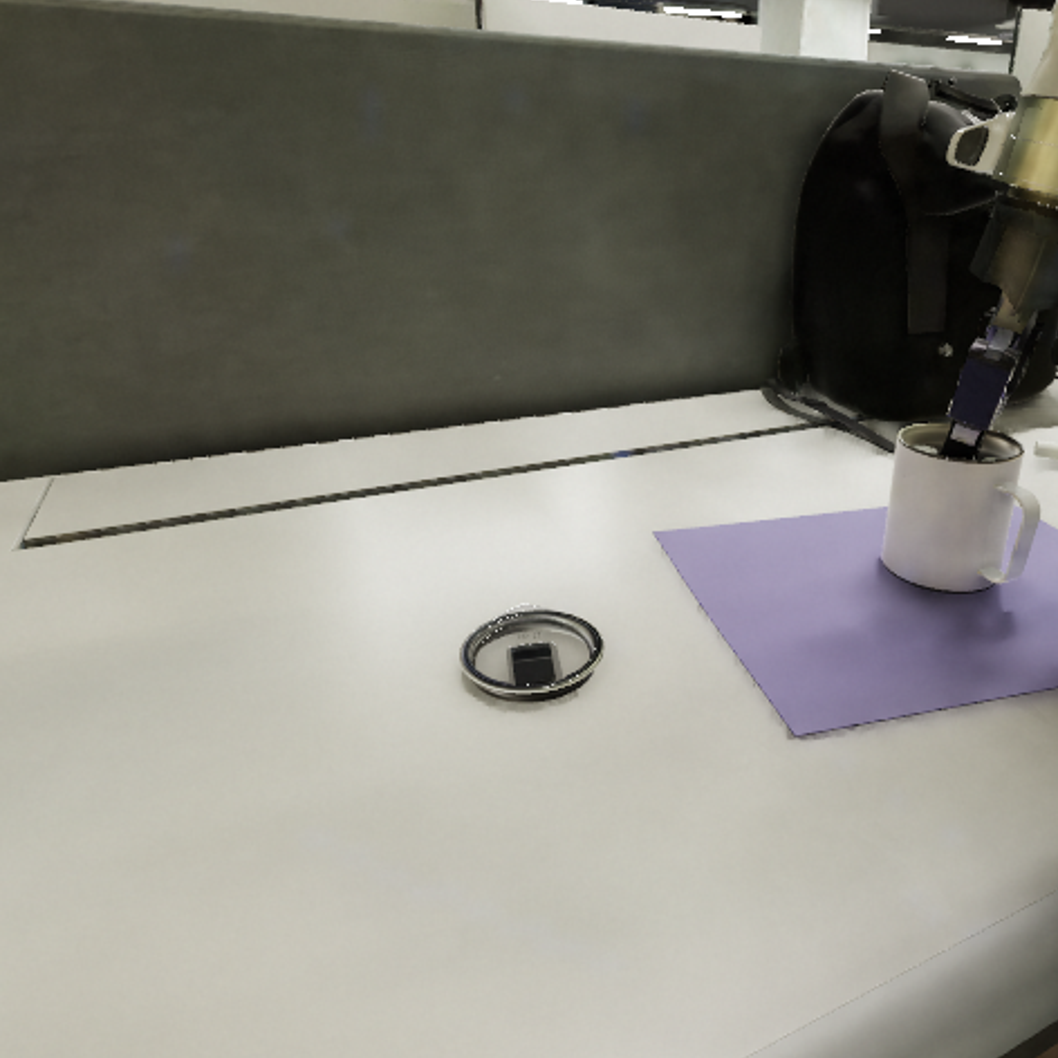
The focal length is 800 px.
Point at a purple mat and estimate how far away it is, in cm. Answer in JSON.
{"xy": [814, 630], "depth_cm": 51.7}
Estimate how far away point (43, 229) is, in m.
0.706
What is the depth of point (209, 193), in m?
0.751
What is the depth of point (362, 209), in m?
0.812
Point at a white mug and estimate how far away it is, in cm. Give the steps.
Position in the image: (935, 550)
Endpoints: (890, 501), (1039, 521)
Span in the image = sqrt((1039 - 890)^2 + (521 - 501)^2) = 150 px
Physical span: about 9.9 cm
Depth = focal length * physical span / span in the image = 800 * 9.9 / 150 = 52.8 cm
